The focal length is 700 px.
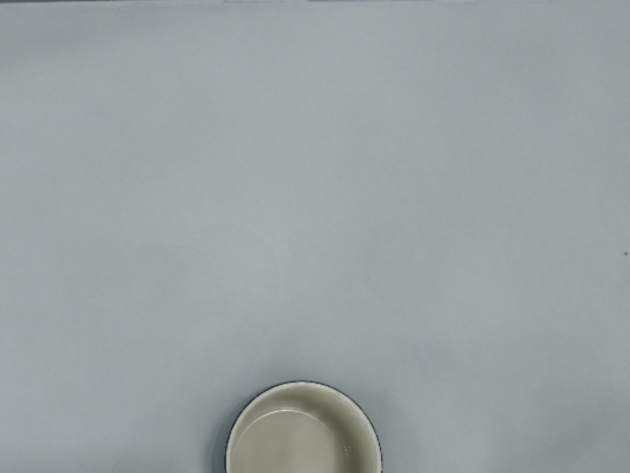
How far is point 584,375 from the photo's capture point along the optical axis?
1.586 ft

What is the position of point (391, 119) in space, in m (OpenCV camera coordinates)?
(0.057, -0.088, 0.536)

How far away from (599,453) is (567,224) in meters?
0.159

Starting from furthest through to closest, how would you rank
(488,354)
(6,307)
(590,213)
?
(590,213) → (488,354) → (6,307)

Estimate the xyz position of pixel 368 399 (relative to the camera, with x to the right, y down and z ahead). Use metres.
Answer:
(0.034, 0.105, 0.457)

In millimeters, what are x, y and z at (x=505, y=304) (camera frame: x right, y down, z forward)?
(130, 47, 494)

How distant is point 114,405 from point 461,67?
36.1 cm

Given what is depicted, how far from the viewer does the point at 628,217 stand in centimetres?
53.2

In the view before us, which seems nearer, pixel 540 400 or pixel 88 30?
pixel 540 400

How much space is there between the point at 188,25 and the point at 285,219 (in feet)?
0.581

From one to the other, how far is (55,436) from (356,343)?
200 millimetres

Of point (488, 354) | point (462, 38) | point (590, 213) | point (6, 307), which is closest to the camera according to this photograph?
point (6, 307)

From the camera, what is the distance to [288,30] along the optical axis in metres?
0.553

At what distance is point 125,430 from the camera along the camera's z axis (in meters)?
0.429

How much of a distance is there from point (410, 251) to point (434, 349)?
0.070 m

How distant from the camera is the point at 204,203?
0.491m

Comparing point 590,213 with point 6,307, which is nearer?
point 6,307

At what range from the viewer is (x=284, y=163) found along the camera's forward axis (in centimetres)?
51.1

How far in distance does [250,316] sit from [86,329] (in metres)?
0.107

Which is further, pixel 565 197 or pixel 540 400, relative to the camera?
pixel 565 197

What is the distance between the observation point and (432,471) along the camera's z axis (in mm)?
447

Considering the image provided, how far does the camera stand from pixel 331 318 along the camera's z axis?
1.554 feet

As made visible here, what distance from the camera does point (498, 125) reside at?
0.547 meters
